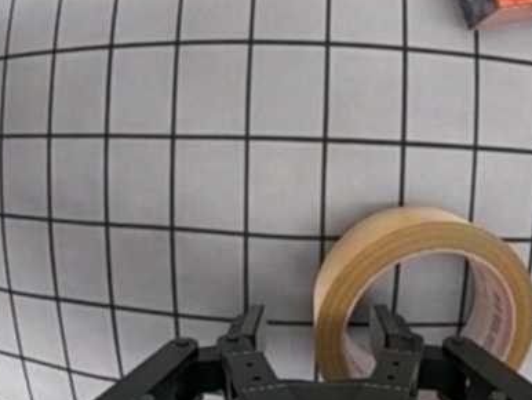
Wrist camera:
Robot: what's my move to the spot at <483, 291> in my own frame, on all axes? In centimetres, please. Positive means right and up and forward. Answer: [8.4, 1.2, 0.8]
